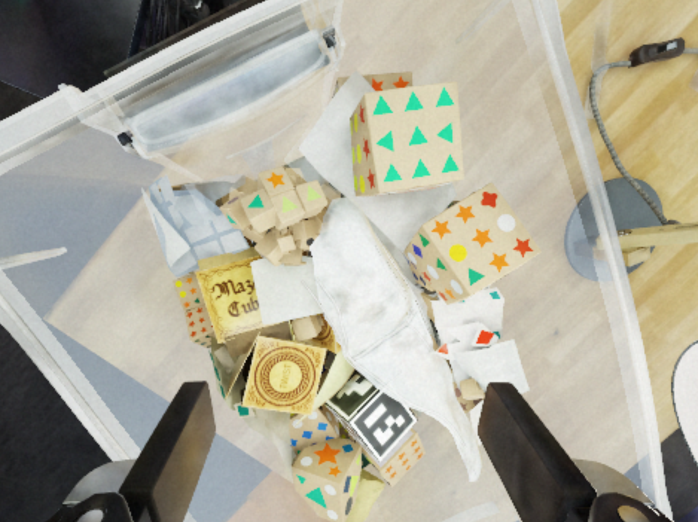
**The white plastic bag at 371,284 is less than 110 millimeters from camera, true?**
no

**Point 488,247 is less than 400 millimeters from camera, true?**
yes

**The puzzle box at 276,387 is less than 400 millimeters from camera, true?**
yes

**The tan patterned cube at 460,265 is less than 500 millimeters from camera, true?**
yes

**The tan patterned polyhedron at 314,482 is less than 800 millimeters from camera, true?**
yes

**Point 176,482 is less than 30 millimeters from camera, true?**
no

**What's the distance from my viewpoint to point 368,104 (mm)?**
approx. 202 millimeters

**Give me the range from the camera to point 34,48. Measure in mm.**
approx. 340 millimeters

